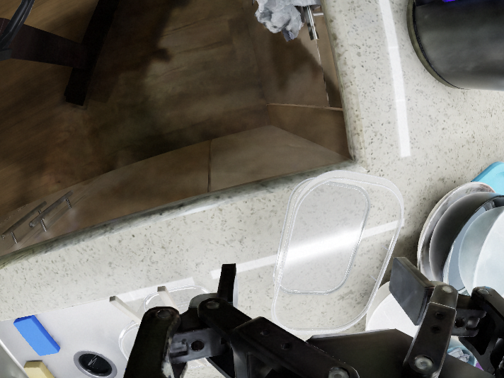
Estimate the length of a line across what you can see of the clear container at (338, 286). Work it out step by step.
Real size ≈ 13.0 cm
Edge pixels: (279, 243), (387, 266)
Apparent size = √((387 - 279)² + (266 - 243)²) = 110 px
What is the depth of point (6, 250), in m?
0.477
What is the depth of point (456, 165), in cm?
35.1
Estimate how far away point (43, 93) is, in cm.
91.2
